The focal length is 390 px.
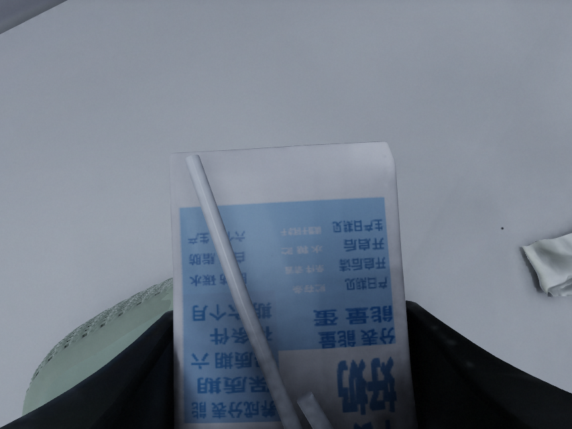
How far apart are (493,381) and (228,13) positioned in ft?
1.112

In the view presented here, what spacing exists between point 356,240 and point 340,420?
0.045m

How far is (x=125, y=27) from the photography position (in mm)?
328

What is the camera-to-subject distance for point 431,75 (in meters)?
0.329

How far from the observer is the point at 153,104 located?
0.319 metres

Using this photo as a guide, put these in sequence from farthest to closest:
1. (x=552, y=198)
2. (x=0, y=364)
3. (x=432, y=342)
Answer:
1. (x=552, y=198)
2. (x=0, y=364)
3. (x=432, y=342)

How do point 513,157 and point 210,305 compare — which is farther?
point 513,157

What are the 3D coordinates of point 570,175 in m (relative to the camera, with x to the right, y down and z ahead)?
(0.226, -0.031, 0.319)

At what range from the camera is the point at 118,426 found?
6.9 cm

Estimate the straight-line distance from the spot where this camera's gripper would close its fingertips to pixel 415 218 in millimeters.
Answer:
214

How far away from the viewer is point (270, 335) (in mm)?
100

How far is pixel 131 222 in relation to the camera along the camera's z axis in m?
0.304

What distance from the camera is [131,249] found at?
0.988ft

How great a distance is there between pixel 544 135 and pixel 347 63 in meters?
0.169

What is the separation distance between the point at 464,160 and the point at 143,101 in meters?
0.265

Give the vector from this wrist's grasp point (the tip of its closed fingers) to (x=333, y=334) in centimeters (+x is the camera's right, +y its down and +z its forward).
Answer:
(1.1, -0.6, -2.4)

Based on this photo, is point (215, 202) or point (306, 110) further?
point (306, 110)

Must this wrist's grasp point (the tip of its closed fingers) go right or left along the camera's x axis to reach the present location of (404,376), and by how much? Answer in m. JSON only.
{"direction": "right", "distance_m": 0.029}

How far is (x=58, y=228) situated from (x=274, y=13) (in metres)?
0.251

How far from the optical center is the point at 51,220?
11.92 inches

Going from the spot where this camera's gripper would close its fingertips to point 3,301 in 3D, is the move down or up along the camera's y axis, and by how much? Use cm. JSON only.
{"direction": "down", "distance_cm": 3.0}

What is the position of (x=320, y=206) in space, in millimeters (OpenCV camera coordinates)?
(9, -2, 105)

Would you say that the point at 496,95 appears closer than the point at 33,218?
No

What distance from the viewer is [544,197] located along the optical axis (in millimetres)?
316

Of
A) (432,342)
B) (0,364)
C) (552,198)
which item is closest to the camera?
(432,342)

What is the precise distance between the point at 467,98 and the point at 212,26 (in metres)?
0.221

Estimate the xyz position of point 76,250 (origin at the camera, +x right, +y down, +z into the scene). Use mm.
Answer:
(-164, 28, 300)
